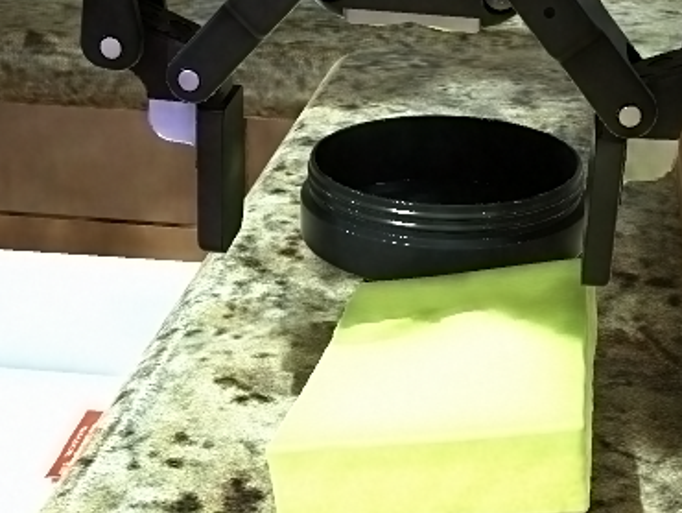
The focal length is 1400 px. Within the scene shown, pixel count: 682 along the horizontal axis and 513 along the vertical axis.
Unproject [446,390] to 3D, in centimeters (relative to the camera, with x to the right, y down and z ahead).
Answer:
(2.4, 3.0, 31.5)

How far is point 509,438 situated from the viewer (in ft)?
0.947

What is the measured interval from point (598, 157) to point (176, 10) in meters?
0.480

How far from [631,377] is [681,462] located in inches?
1.73

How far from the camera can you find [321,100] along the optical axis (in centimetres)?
61.6

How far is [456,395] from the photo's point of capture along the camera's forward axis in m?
0.311

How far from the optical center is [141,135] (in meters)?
0.749

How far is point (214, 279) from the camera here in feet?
1.452

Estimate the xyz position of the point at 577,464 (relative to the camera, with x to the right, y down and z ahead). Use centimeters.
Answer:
(4.9, 4.3, 28.8)

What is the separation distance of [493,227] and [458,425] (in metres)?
0.141

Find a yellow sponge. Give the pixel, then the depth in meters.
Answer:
[517, 416], 0.294 meters

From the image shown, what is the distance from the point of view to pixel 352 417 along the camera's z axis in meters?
0.309

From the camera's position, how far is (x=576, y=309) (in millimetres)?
349

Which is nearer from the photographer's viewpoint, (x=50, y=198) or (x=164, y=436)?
(x=164, y=436)

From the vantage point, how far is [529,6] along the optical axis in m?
0.300

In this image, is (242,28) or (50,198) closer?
(242,28)

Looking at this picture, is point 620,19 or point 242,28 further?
point 620,19

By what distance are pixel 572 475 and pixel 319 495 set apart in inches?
2.14
